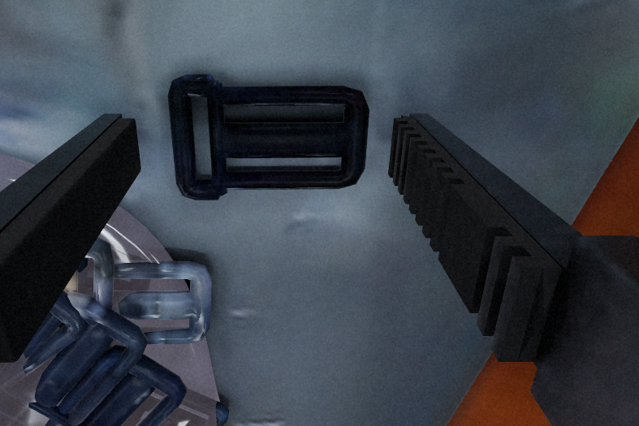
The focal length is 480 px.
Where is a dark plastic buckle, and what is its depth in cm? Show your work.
Location: (246, 139)
Endpoints: (171, 137), (367, 137)
Span in pixels = 367 - 171 = 196 px
Real span ~ 4.3 cm
Depth = focal length * real span / span in pixels = 480 * 4.3 / 196 = 10.5 cm
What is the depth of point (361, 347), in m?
0.14
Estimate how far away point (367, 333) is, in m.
0.13
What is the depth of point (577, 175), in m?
0.12
